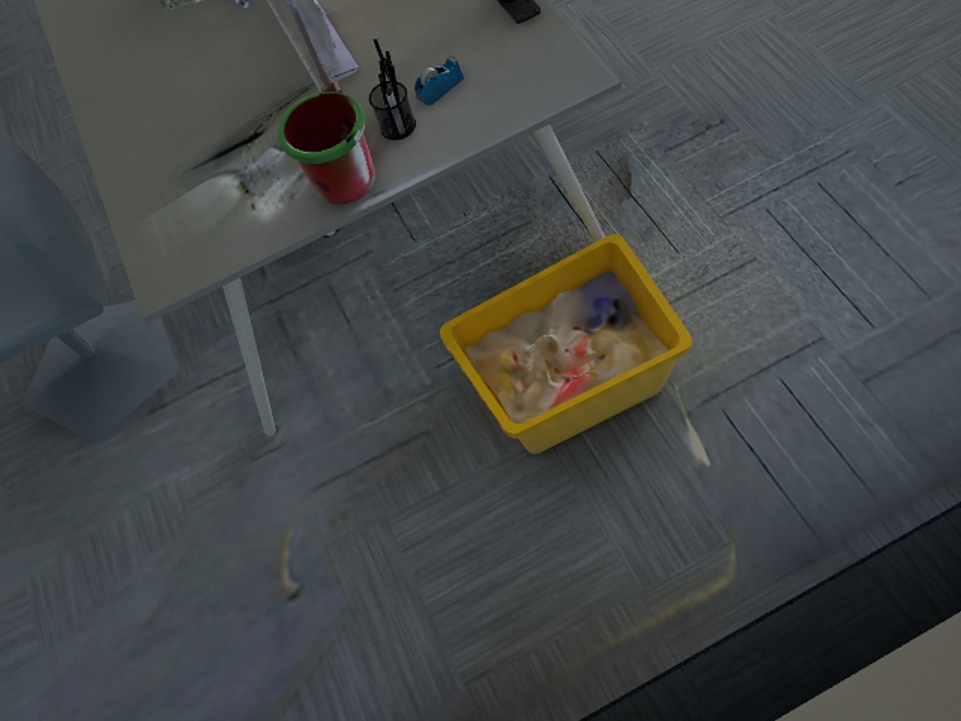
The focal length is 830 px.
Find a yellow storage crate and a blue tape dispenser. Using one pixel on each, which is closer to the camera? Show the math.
Yellow storage crate: at (637, 379), depth ≈ 215.9 cm
Blue tape dispenser: at (446, 74), depth ≈ 196.1 cm
Depths: 196.1 < 215.9
Answer: blue tape dispenser
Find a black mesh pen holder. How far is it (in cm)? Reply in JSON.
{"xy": [397, 125], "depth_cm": 190.1}
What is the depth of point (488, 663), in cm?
209.0
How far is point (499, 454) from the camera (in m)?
2.348
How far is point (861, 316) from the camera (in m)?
2.377
